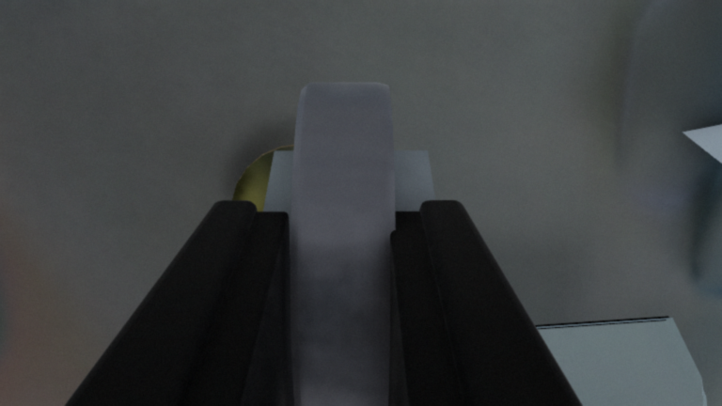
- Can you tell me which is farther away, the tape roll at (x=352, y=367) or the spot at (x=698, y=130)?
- the spot at (x=698, y=130)
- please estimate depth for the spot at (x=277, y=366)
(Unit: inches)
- approximately 2.5 inches
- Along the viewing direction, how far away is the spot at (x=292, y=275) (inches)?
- approximately 2.6 inches
